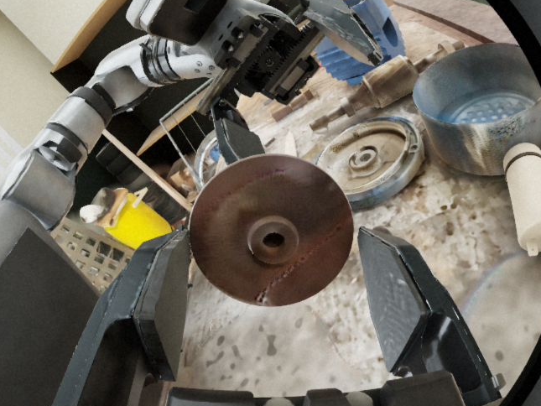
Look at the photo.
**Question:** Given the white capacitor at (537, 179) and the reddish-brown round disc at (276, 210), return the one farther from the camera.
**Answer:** white capacitor

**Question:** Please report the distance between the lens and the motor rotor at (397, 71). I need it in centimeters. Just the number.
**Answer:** 30.1

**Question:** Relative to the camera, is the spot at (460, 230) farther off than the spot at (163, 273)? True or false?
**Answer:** true

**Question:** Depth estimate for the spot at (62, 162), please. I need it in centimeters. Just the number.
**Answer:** 28.1

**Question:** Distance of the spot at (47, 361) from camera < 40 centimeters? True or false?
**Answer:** true

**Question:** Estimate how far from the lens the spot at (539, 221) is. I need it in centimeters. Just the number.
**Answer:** 12.1

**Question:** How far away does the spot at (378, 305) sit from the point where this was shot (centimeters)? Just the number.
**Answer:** 8.6

